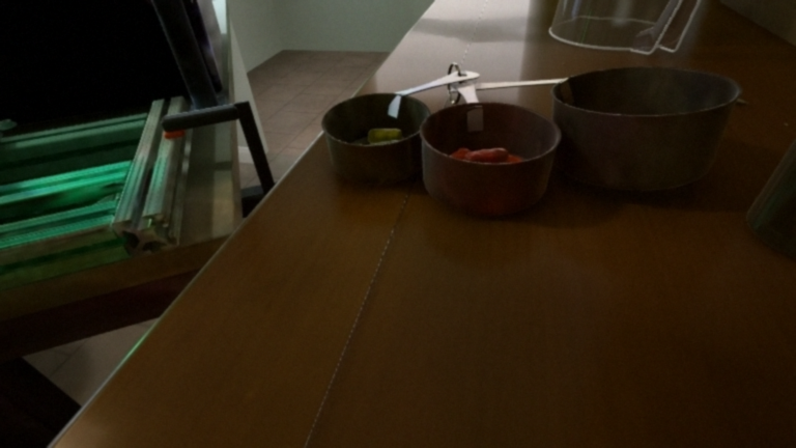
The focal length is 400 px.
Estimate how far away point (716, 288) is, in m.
0.16
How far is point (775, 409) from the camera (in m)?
0.12
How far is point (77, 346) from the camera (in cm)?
120.5
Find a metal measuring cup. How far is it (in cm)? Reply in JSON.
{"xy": [684, 110], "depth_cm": 22.8}
